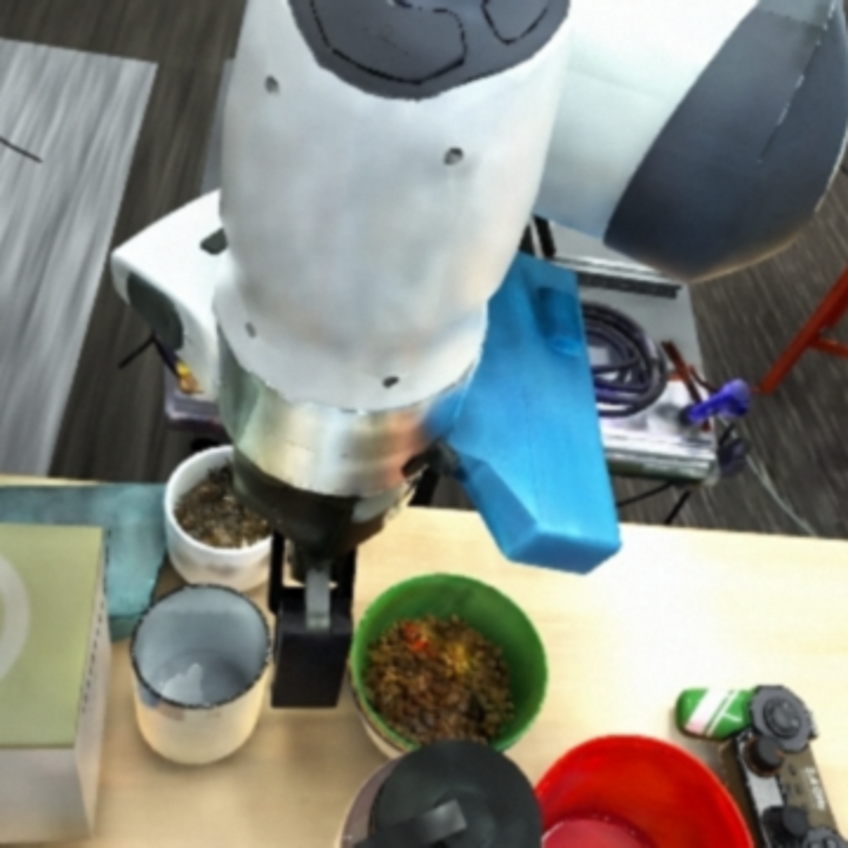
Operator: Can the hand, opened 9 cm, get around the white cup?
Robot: yes
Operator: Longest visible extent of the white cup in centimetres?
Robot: roughly 10.6 cm
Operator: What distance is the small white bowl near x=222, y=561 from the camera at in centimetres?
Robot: roughly 66.3 cm
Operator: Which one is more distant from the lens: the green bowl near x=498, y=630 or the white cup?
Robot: the green bowl
